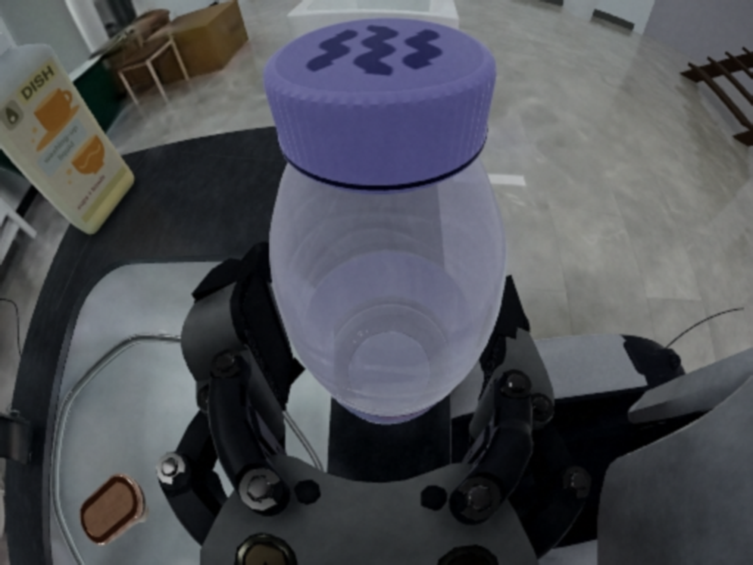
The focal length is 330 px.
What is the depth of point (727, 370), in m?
0.132
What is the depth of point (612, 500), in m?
0.165
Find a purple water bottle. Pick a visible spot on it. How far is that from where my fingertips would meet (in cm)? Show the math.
Where the fingertips would meet: pixel (387, 282), depth ≈ 13.1 cm
Purple water bottle: pixel (425, 272), depth ≈ 5.4 cm
Forward = object depth − fingertip depth = 5.4 − 13.1 = -7.7 cm
Right of the fingertips ≈ 0.4 cm
Down from the fingertips ≈ -0.2 cm
Total distance = √(forward² + right² + down²) = √((-7.7)² + 0.4² + (-0.2)²) = 7.7 cm
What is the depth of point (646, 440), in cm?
19.4
